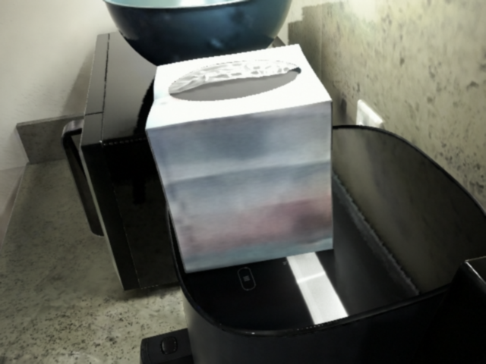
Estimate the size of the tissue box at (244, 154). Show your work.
Actual size: about 16.4 cm
Opposite edges: (228, 54), (262, 260)
Size in the image = sqrt((262 - 228)^2 + (260 - 54)^2) = 209 px
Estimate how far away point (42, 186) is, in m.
1.03
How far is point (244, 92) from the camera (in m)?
0.33
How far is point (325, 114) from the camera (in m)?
0.31
